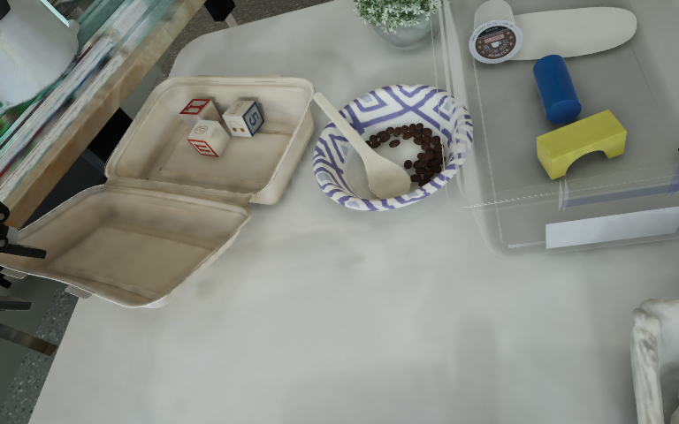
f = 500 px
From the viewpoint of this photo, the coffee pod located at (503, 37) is 489mm away.
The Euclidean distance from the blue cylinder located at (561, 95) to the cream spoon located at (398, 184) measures 160mm.
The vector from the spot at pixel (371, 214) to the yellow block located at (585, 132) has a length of 192mm.
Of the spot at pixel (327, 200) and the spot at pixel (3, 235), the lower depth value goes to the spot at pixel (3, 235).
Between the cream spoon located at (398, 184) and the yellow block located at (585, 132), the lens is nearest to the yellow block.
